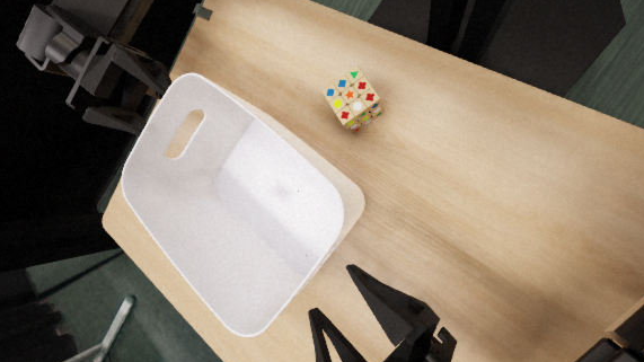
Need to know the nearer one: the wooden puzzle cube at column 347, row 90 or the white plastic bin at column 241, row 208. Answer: the wooden puzzle cube
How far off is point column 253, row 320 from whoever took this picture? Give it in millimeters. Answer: around 261 millimeters
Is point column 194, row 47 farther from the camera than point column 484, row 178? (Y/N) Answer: Y
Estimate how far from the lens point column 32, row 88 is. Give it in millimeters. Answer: around 1027 millimeters
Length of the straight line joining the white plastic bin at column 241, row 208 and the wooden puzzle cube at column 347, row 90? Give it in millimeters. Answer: around 260 millimeters
